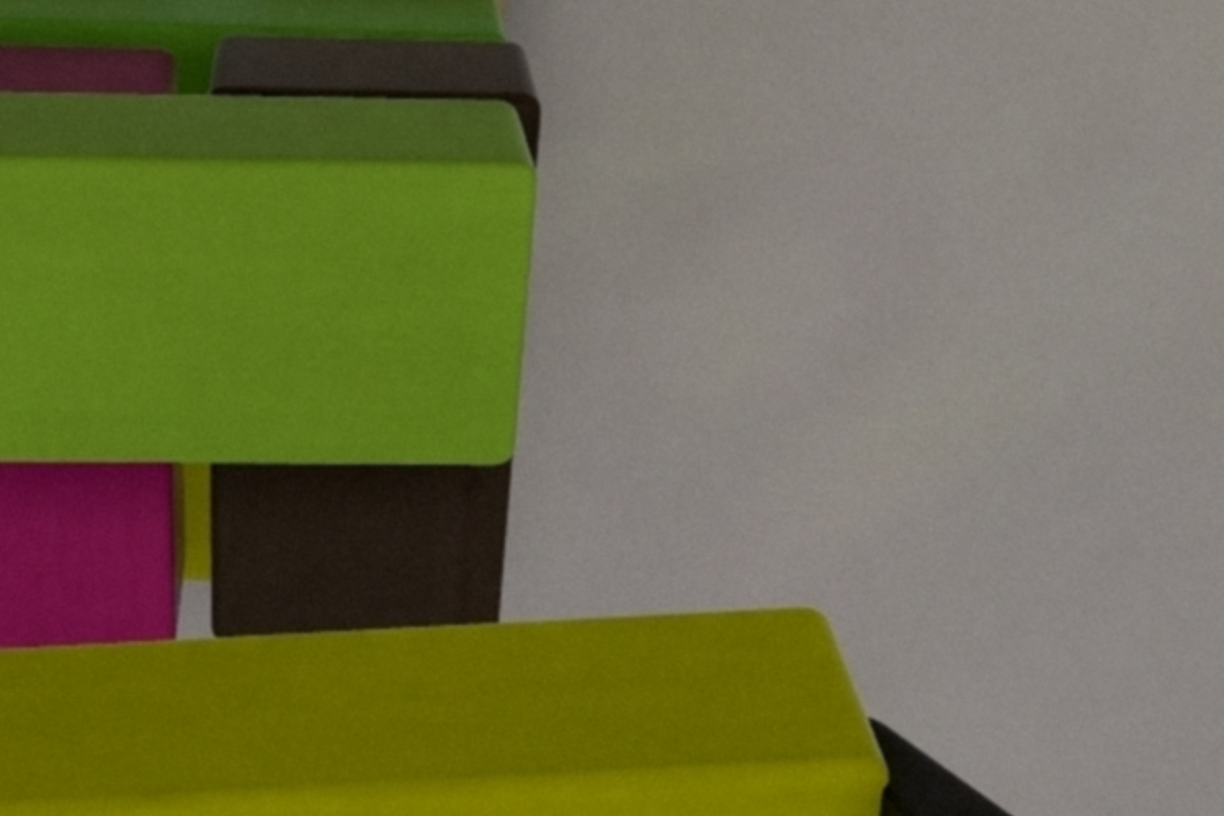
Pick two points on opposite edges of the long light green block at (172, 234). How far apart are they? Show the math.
Actual size ≈ 3.0 cm
Opposite edges: (169, 462), (174, 94)
Apparent size = √((174 − 169)² + (462 − 94)²) = 368 px
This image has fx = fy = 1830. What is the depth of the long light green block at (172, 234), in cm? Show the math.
Depth = focal length × actual size ÷ apparent size = 1830 × 3.0 ÷ 368 = 14.9 cm
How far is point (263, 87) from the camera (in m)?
0.151
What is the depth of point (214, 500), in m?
0.170
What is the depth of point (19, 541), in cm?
17.1
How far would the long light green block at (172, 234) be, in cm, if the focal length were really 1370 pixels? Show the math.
Depth = focal length × actual size ÷ apparent size = 1370 × 3.0 ÷ 368 = 11.2 cm
